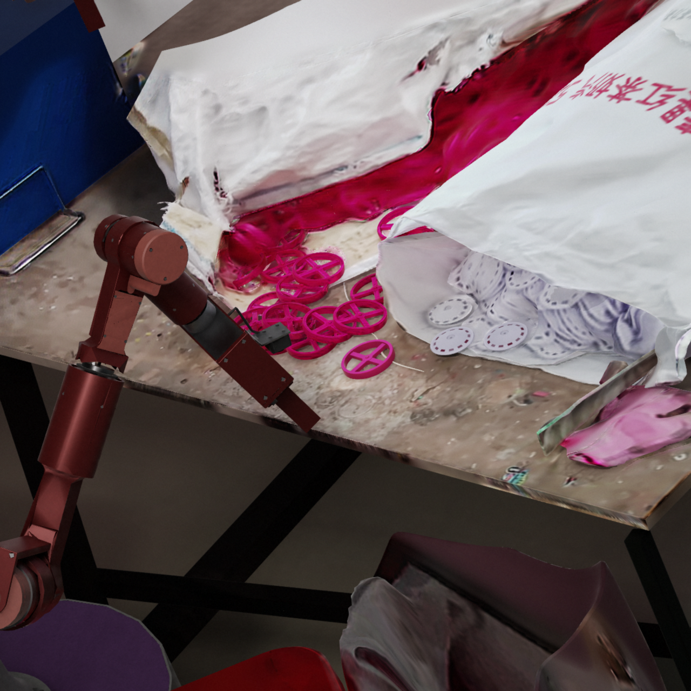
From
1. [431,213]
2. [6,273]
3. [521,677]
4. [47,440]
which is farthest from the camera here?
[6,273]

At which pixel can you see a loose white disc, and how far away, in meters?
(461, 309), 3.143 meters

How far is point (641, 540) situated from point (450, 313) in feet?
1.529

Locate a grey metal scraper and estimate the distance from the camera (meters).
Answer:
(594, 400), 2.875 meters

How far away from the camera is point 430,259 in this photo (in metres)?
3.186

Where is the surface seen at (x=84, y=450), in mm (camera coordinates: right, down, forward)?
(-262, 105, 2716)

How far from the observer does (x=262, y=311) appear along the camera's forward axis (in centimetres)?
326.3

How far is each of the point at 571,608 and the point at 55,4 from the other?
1.108 m

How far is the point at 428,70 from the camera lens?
346.4cm

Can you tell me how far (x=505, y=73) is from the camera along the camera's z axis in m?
3.448

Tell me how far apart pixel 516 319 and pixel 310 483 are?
1.158 m

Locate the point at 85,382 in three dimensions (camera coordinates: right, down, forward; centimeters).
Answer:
(-26.0, 3.7, 270.9)

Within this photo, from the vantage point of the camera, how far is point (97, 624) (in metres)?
3.592

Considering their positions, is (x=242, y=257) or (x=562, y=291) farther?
(x=242, y=257)

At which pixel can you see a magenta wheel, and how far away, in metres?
(379, 367), 3.105 metres

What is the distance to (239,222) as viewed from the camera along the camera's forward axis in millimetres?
3368

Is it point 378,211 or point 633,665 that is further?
point 378,211

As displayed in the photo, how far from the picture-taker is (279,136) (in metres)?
3.377

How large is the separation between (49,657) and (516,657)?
66.6 cm

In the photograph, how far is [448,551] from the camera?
10.755 ft
